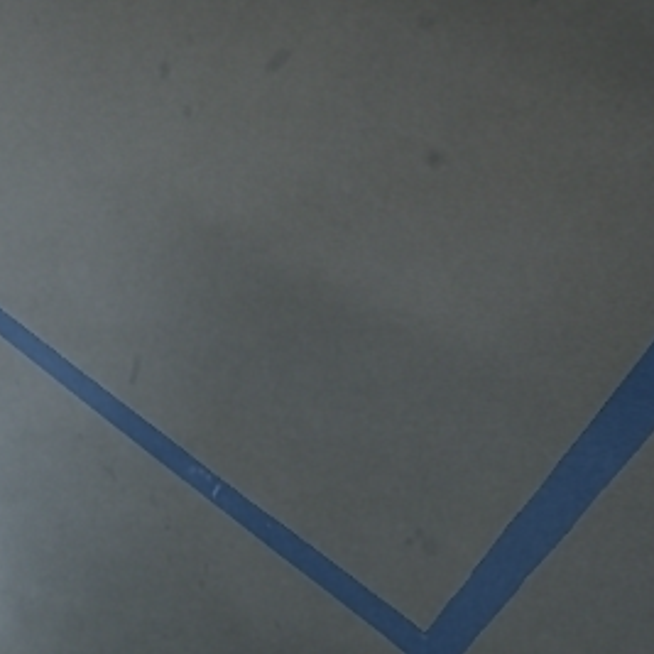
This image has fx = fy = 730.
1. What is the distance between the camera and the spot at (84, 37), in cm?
21.0 centimeters
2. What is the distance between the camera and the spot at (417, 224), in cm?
19.1 centimeters
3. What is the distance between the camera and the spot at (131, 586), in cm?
26.6 centimeters
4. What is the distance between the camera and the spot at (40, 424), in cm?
26.2 centimeters
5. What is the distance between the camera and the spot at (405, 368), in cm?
20.3 centimeters
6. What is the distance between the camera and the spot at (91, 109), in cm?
21.6 centimeters
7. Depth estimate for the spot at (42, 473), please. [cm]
26.9 centimeters
